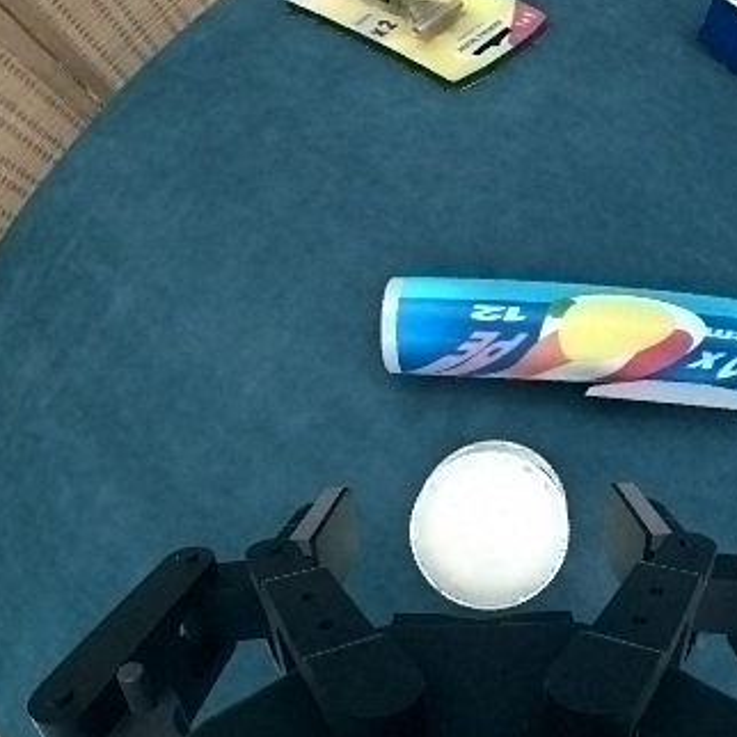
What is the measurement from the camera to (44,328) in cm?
33.9

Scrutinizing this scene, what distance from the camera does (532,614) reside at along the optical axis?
79mm

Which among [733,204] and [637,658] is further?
[733,204]

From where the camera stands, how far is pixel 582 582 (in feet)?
0.732

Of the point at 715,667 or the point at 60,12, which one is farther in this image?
the point at 60,12

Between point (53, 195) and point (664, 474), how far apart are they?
0.474 metres

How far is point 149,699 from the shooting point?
67 millimetres

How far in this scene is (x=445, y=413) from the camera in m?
0.257

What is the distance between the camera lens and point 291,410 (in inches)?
10.90

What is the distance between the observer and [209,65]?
1.175 feet

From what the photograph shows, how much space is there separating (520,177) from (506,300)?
0.103 metres

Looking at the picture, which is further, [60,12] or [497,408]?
[60,12]

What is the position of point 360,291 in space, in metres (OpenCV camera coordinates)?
(-0.005, -0.041, 0.282)

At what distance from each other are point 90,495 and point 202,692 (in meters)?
0.255

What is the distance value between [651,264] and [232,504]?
0.852 feet

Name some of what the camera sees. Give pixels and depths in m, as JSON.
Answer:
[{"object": "white paper cup", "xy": [506, 504], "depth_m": 0.164}, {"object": "yellow razor package", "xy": [449, 21], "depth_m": 0.307}]

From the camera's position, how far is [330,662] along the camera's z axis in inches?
2.34

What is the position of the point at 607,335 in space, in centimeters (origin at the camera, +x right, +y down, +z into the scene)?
(9.9, -1.5, 20.3)
